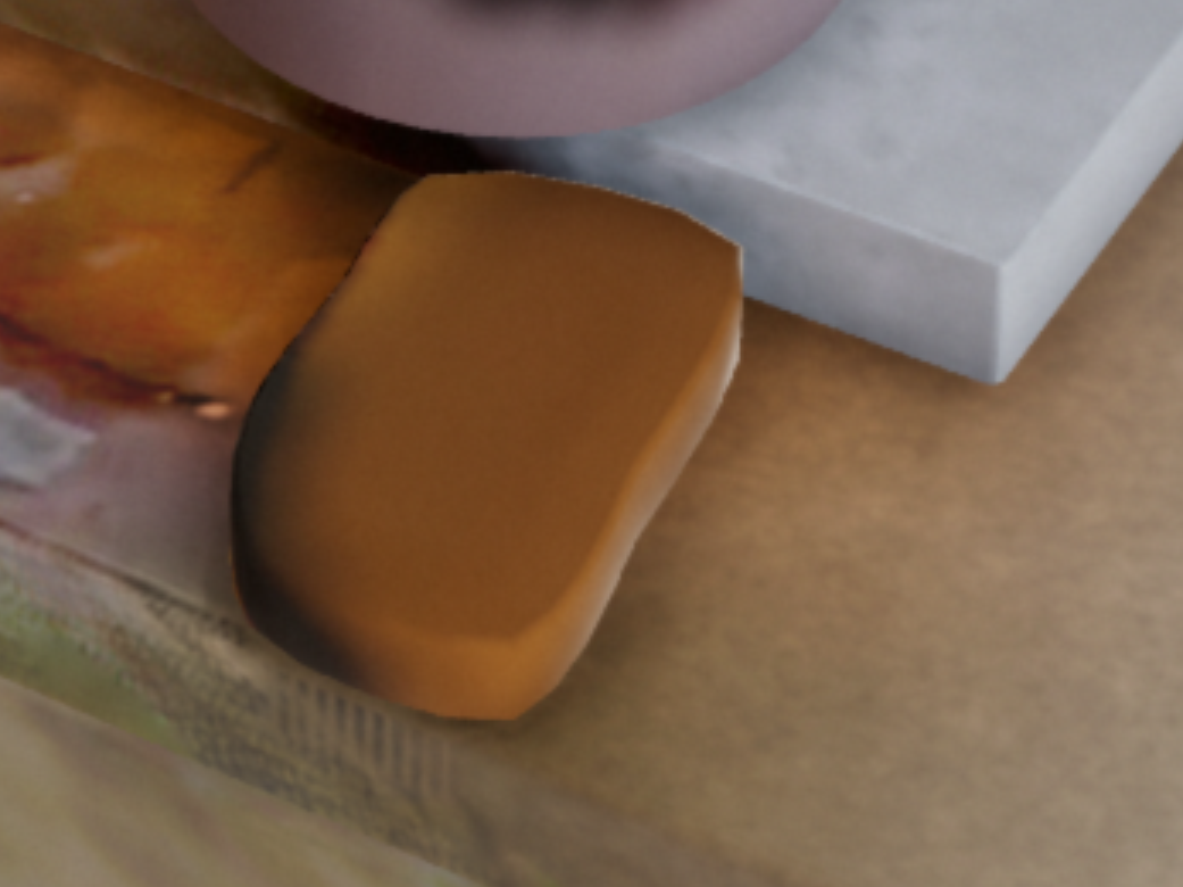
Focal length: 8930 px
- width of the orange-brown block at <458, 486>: 4 centimeters
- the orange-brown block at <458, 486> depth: 88 centimeters
